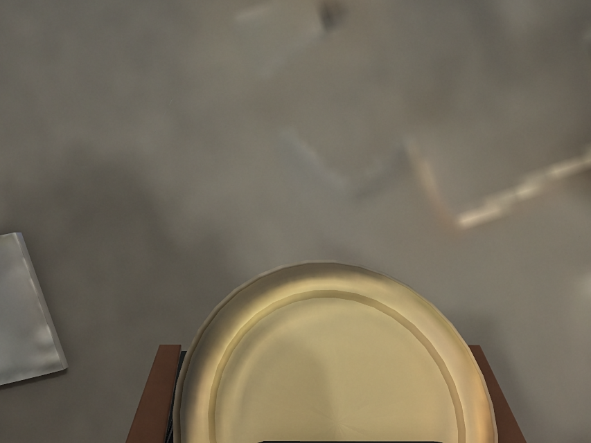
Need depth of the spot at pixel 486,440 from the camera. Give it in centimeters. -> ~11 cm
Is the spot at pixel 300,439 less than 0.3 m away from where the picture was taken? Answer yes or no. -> yes
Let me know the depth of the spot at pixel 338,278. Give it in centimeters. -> ~12 cm
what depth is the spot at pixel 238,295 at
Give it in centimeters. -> ~12 cm
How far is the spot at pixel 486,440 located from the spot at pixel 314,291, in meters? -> ~0.03 m
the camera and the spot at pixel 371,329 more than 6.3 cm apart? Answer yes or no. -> yes
